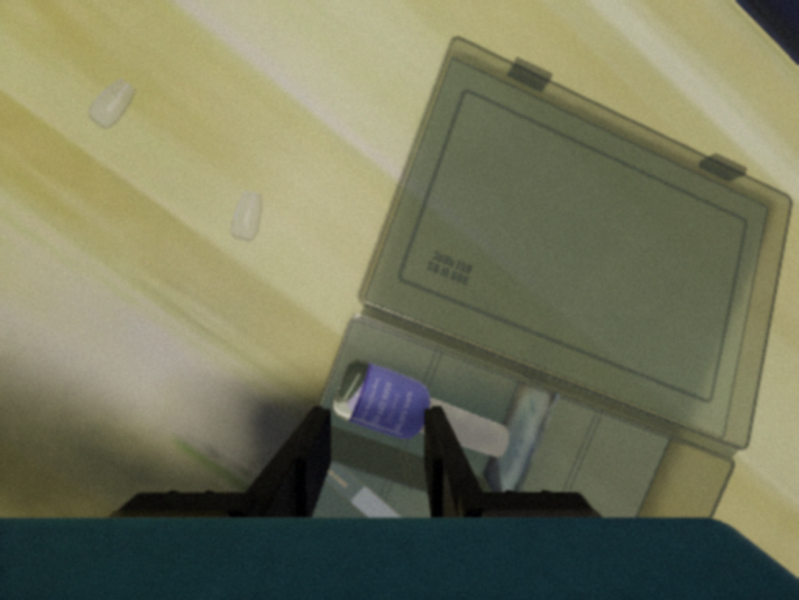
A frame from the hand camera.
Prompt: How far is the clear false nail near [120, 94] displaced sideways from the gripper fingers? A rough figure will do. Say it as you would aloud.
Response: left by twelve centimetres

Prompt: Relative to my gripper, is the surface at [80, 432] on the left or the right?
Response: left

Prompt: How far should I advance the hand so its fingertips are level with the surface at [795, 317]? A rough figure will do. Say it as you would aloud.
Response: seven centimetres

